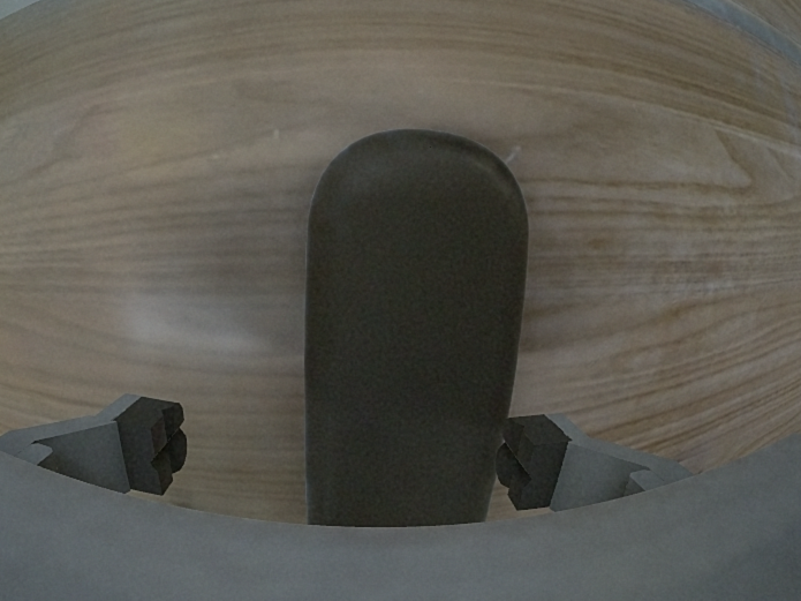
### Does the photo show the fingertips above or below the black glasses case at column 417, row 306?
below

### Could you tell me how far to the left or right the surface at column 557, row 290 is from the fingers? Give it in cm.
right by 8.0

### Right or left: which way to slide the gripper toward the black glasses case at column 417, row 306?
right

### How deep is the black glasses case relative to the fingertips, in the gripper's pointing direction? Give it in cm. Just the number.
1.4

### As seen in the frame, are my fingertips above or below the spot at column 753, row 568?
above

